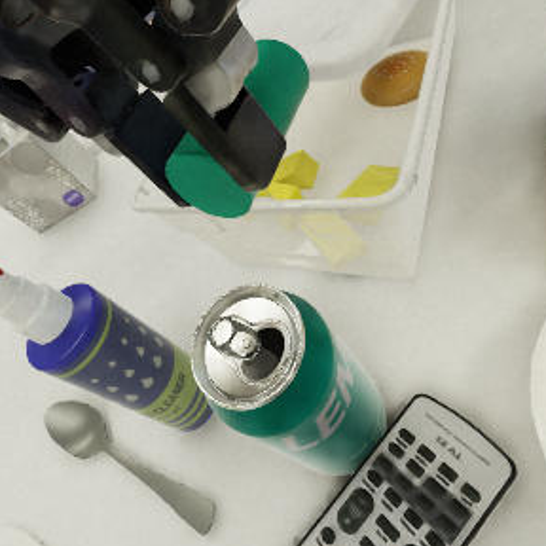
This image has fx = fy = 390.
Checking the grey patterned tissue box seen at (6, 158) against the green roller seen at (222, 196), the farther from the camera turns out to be the grey patterned tissue box.
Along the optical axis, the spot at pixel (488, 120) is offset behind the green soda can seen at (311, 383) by 162 millimeters.
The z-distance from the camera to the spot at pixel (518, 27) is 362 millimeters.
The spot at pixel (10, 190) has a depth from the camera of 469 millimeters.
